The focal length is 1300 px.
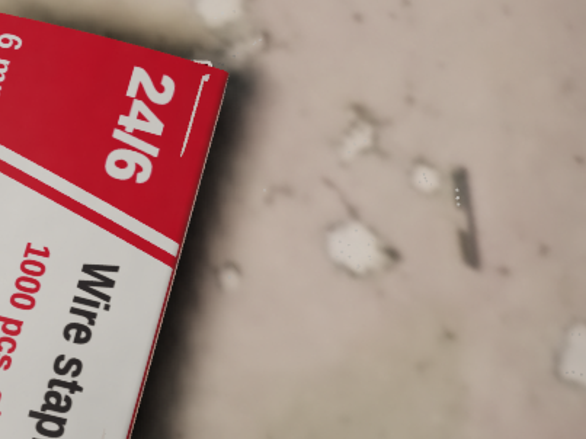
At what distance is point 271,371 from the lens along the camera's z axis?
0.15 meters

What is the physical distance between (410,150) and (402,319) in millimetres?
20

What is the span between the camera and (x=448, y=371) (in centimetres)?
15.1

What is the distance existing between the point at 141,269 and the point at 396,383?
0.03 m

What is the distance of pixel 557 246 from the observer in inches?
6.05

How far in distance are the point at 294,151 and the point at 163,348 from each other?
1.09 inches

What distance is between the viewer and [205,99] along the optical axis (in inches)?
5.57

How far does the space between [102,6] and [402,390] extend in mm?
58

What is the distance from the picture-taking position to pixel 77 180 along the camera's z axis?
0.14 metres

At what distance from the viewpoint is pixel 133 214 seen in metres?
0.14

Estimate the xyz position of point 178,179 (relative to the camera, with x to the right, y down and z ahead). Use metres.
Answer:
(-0.012, -0.004, 0.140)

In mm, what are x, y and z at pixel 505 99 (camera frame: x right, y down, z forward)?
(26, -15, 157)

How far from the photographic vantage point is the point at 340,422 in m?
0.15

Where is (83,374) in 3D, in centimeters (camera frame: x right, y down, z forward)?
(-2.1, 1.6, 13.5)

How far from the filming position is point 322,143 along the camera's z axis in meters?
0.15

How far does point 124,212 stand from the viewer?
0.454ft
